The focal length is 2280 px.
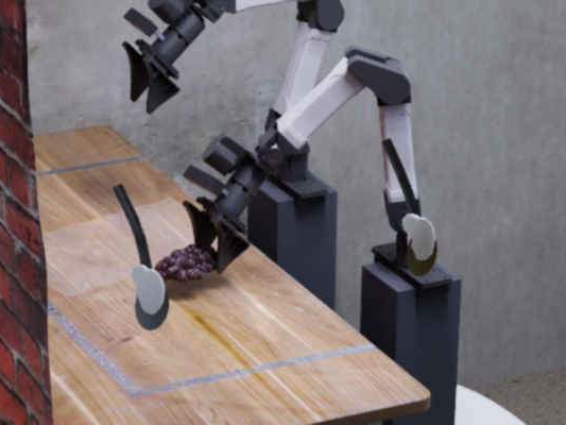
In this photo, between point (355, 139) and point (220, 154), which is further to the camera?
point (355, 139)

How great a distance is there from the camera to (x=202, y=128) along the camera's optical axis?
525.4 centimetres

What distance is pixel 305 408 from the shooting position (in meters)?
3.839

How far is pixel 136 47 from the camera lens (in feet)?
16.777

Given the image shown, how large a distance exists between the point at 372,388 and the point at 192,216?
0.572m

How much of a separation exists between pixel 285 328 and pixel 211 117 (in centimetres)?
121.6

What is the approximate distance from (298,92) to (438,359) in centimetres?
66.2

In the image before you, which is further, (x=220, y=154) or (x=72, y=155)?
(x=72, y=155)

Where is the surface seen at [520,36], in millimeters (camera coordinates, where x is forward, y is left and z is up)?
(5553, -580, 428)

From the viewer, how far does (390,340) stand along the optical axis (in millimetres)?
4350

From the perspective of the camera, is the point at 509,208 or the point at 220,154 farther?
the point at 509,208

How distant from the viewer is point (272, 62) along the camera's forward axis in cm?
527.7

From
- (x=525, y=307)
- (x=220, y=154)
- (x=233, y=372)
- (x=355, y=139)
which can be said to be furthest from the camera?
(x=525, y=307)

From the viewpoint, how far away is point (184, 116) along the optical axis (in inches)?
205.64

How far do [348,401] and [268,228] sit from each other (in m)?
0.955

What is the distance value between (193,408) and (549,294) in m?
2.187

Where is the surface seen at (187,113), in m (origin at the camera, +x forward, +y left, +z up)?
(5.224, 0.219, 0.227)

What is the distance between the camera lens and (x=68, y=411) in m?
3.817

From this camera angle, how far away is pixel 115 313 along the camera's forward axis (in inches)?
164.57

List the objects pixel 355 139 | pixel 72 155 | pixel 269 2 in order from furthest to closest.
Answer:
pixel 355 139 → pixel 72 155 → pixel 269 2

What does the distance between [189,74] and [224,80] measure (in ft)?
0.297

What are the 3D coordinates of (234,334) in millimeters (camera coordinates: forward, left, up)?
(4106, 88, -219)

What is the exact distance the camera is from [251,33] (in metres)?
5.228
